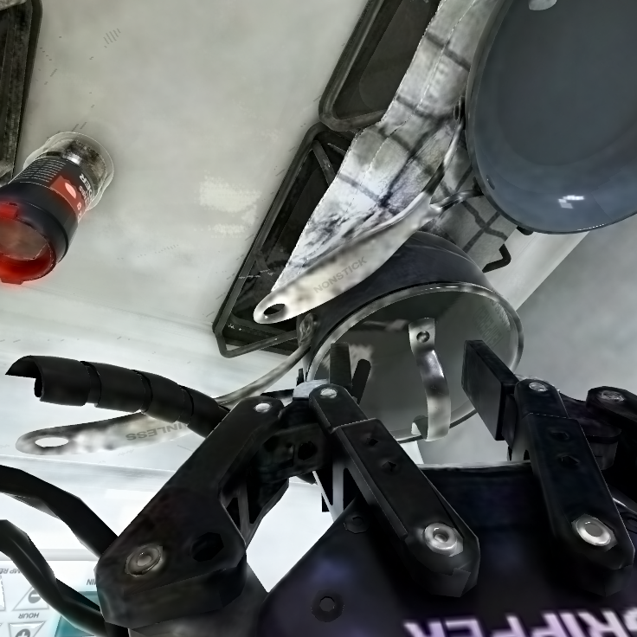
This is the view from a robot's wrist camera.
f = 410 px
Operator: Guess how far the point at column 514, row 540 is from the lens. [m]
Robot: About 0.075 meters.
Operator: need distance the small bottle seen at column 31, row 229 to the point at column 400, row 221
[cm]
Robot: About 19.3 centimeters.
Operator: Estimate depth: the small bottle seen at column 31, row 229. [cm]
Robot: About 21.3 centimeters.
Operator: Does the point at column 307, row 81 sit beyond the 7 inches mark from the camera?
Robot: Yes.
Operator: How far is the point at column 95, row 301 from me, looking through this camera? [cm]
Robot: About 36.8 centimeters.
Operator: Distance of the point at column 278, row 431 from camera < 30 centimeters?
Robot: Yes.
